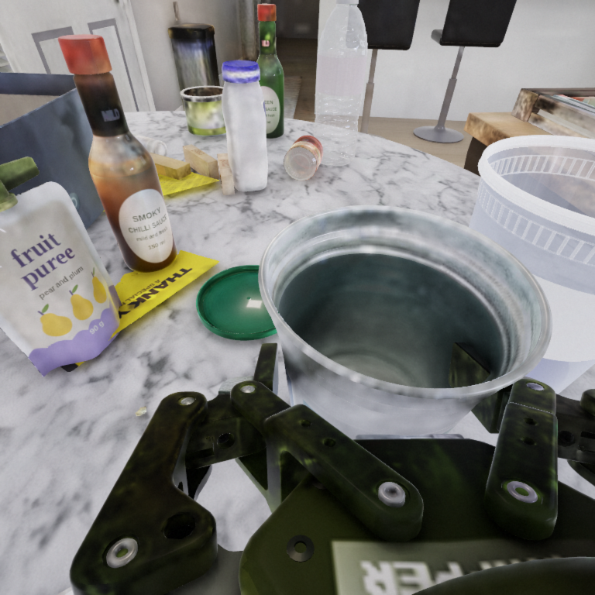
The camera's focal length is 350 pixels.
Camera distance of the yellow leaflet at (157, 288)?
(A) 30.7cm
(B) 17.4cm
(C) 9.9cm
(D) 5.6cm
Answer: (A) 30.7cm
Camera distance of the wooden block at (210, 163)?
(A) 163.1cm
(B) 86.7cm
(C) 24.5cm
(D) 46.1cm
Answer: (D) 46.1cm
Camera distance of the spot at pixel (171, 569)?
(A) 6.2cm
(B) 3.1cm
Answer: (A) 6.2cm
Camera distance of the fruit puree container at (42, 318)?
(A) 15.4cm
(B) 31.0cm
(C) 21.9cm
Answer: (C) 21.9cm
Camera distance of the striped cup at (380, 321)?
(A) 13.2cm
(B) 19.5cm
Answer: (B) 19.5cm
